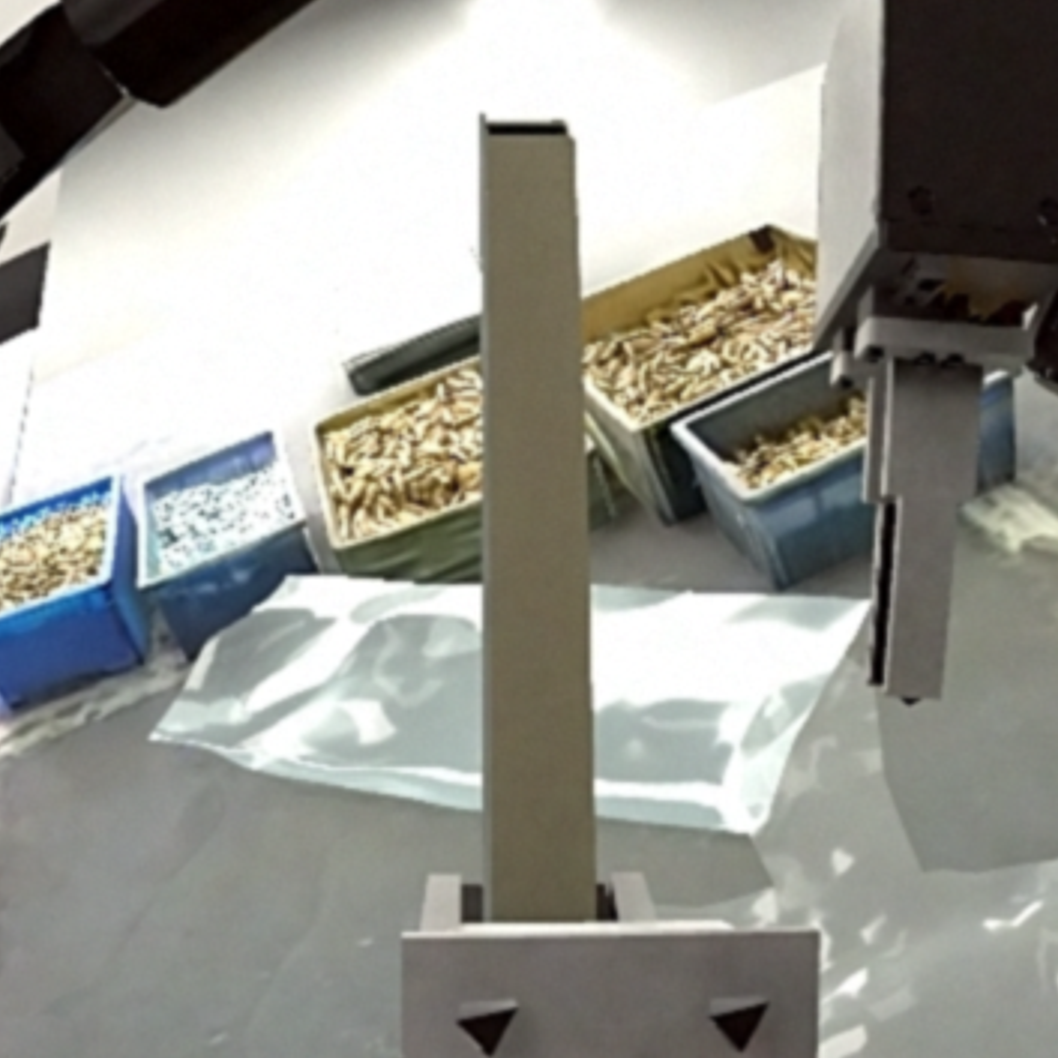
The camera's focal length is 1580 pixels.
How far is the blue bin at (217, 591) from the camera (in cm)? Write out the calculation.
True size ≈ 9.3 cm
Edge pixels: (138, 583), (305, 511)
Apparent size = sqrt((305 - 138)^2 + (583 - 511)^2) = 182 px
Depth = focal length * true size / apparent size = 1580 * 9.3 / 182 = 80.7 cm
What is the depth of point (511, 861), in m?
0.188
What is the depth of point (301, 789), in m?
0.688
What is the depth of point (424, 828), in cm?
63.5
